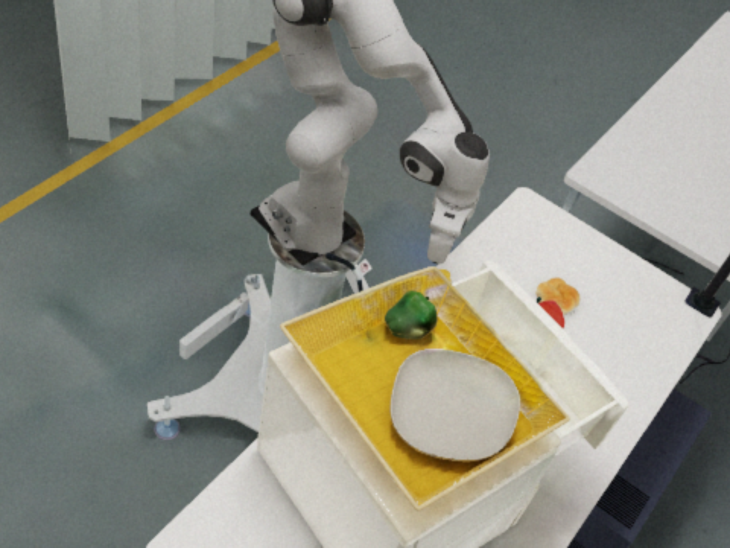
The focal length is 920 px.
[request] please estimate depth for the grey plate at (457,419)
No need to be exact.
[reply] The camera is 1.6 m from the grey plate at (457,419).
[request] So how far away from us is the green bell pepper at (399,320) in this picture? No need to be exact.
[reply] Roughly 1.6 m.
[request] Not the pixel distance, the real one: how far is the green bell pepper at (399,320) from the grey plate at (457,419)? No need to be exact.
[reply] About 0.2 m.
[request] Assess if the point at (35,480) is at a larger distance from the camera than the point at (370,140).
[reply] no
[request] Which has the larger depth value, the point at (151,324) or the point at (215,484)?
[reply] The point at (151,324) is farther.
